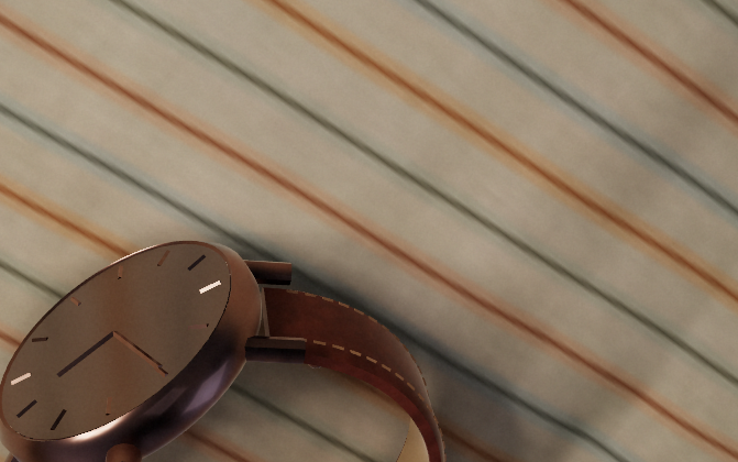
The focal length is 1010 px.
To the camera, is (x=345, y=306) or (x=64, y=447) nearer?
(x=64, y=447)

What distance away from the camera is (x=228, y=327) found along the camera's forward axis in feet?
0.345

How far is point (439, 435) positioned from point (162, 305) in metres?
0.037

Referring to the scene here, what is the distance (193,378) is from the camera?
101 mm

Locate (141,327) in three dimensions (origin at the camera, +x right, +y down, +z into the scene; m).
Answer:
(-0.025, 0.011, 0.111)

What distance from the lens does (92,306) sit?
0.392 feet

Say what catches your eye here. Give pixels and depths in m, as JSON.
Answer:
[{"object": "wristwatch", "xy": [108, 345], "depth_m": 0.111}]

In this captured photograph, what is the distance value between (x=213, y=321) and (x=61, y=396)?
0.019m

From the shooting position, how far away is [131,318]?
11.4 cm

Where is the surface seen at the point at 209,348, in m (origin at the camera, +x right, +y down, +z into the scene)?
(-0.016, 0.012, 0.103)

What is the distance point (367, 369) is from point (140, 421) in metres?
0.027

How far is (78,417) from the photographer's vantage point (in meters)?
0.103

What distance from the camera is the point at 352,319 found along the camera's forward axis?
120mm

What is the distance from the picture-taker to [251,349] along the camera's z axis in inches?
4.18

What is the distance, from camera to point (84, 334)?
11.5cm

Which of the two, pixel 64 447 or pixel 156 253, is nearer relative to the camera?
pixel 64 447
